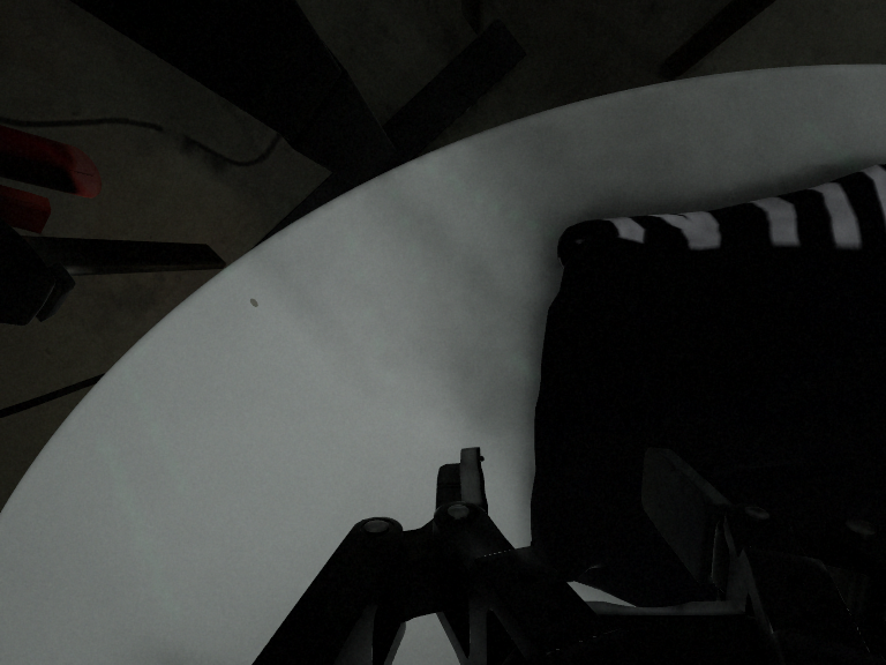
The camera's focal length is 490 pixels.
Give the straight-line distance between pixel (59, 557) and the tool tip.
That's about 23.8 centimeters.

Estimate the sideways and vertical offset of pixel (457, 285) from the gripper's line of sight.
That's 3.3 centimeters left and 5.6 centimeters up.

In the tool frame, what's the up-or-down component of the offset to pixel (29, 147) from the tool axis?
Jog 11.6 centimeters up.

Please report the left/right offset of pixel (29, 147) from the gripper.
I'd say 22.3 centimeters left.

How far ahead of your fingertips is pixel (457, 285), counting only the way the gripper faces?
5.6 centimeters more.

